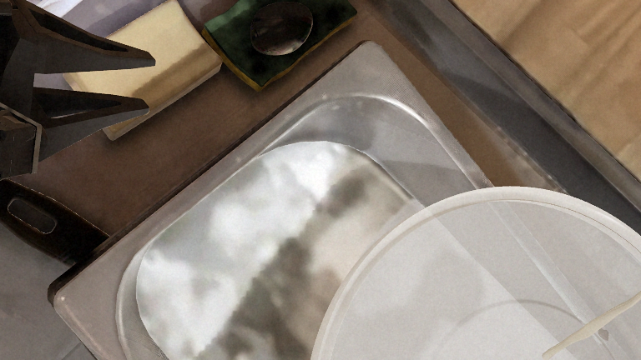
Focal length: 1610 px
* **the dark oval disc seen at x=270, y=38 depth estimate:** 45.7 inches
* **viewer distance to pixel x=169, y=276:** 41.8 inches
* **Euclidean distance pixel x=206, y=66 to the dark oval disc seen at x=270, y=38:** 2.0 inches
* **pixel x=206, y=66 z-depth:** 45.5 inches
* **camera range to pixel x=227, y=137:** 46.1 inches
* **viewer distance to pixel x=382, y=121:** 42.6 inches
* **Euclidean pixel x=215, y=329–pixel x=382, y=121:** 7.0 inches
